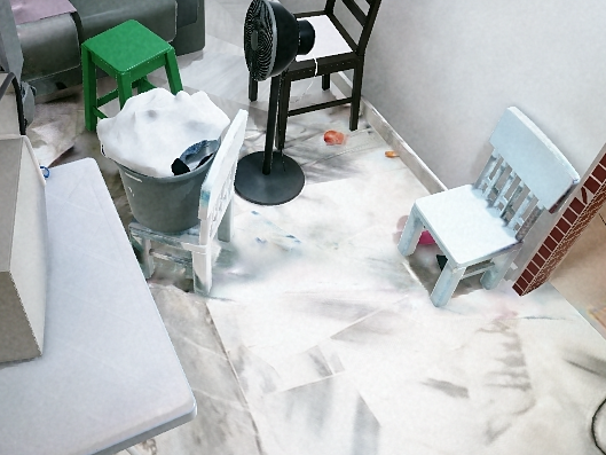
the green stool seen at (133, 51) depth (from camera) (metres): 2.4
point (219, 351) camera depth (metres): 2.2
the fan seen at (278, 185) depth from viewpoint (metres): 2.6
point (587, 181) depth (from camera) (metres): 2.0
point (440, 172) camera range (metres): 2.6
